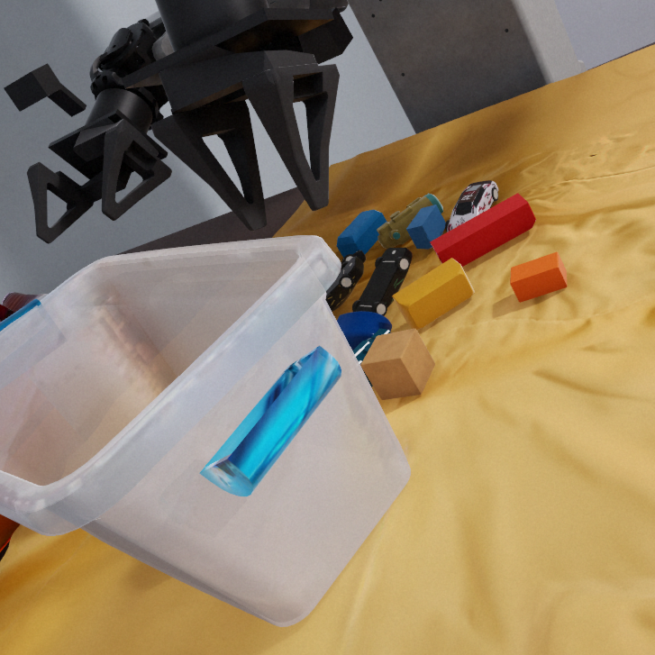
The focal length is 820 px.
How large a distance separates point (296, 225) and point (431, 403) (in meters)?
0.44

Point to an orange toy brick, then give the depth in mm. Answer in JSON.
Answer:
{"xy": [553, 275], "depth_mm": 509}

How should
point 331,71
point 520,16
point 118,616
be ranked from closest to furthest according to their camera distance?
point 331,71 < point 118,616 < point 520,16

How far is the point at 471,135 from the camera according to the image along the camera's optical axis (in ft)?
2.74

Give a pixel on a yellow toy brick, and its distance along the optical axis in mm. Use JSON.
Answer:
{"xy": [436, 288], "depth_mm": 553}

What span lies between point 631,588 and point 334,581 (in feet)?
0.52

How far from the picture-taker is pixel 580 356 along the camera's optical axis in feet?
1.47

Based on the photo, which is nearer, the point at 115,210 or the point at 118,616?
the point at 118,616

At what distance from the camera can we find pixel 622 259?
506mm

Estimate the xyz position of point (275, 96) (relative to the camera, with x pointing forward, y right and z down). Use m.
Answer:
(0.411, -0.026, -0.116)

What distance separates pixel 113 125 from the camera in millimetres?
762

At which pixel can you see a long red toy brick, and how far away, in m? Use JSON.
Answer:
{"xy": [483, 229], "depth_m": 0.593}

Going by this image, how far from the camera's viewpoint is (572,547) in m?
0.35

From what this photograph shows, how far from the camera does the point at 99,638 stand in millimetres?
478

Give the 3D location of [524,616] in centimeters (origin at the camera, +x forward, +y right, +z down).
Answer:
(33.2, 8.0, 11.7)

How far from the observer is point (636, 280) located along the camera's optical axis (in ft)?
1.58

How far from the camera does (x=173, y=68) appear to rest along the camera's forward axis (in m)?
0.43

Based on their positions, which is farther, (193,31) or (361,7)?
(361,7)

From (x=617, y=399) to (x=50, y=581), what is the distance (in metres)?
0.38

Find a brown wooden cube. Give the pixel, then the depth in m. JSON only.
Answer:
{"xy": [408, 375], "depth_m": 0.493}

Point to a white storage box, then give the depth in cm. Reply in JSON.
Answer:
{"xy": [243, 459], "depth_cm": 31.6}

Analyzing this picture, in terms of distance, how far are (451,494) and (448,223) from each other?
0.30m
